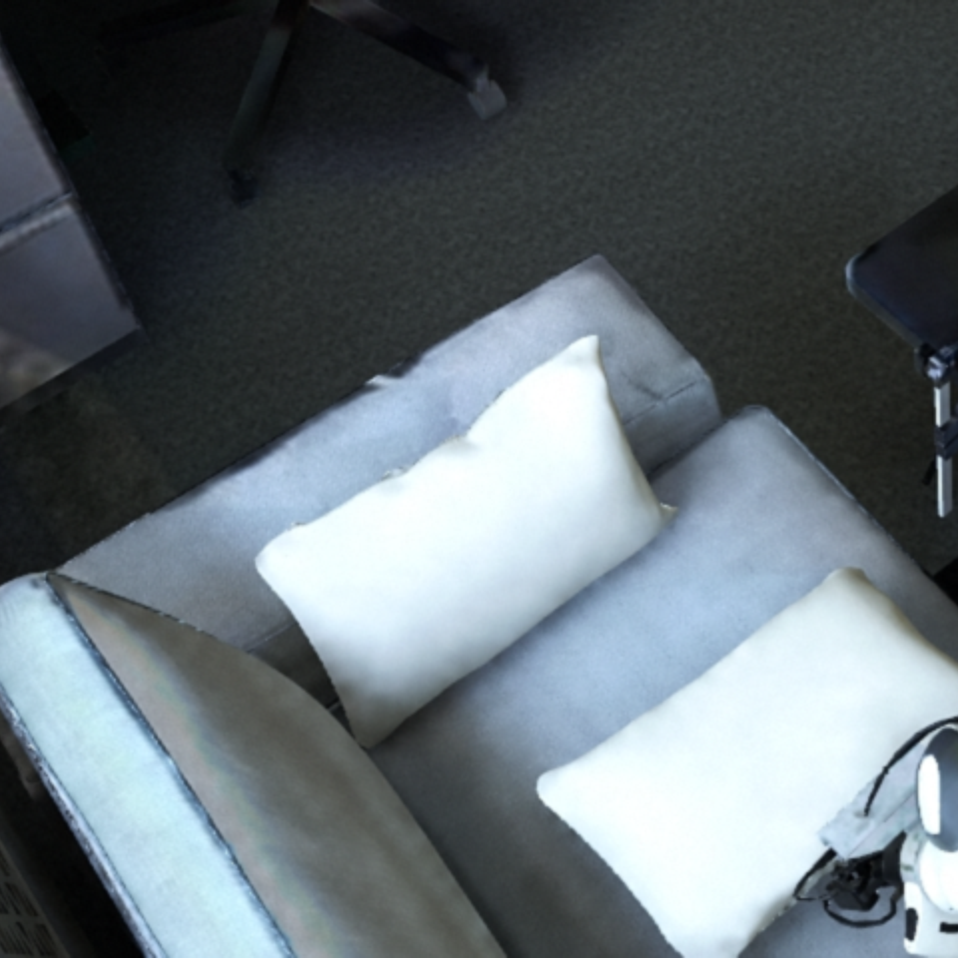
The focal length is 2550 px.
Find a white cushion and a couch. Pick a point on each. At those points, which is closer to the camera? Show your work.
White cushion: at (462, 557), depth ≈ 265.4 cm
Couch: at (202, 809), depth ≈ 225.9 cm
Comparison: 225.9 < 265.4
Answer: couch
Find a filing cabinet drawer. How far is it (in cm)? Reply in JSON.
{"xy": [44, 326], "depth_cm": 353.1}
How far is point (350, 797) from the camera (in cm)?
248.6
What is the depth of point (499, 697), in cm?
276.0
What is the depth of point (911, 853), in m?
2.346
